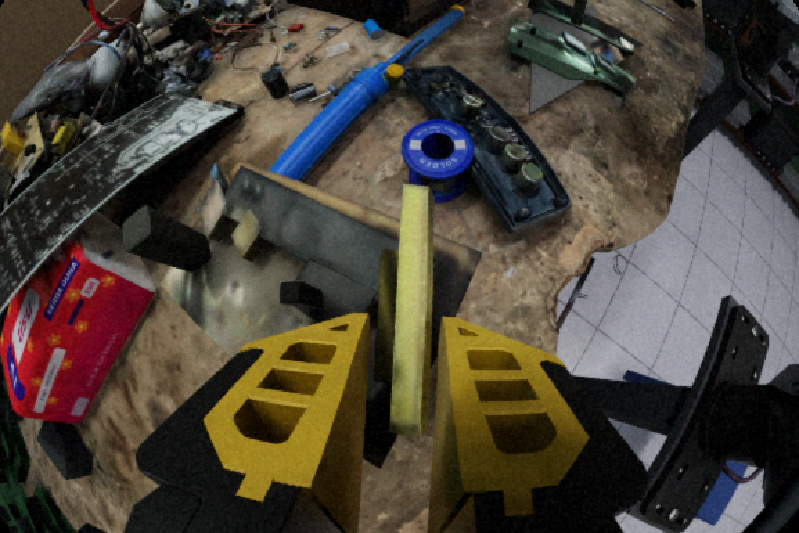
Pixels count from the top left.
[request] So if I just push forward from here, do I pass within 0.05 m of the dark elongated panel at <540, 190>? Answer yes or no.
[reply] no
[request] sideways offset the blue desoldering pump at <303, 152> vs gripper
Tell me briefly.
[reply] Roughly 0.085 m left.
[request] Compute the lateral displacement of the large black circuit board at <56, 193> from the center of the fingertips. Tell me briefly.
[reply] Should be 0.307 m left.
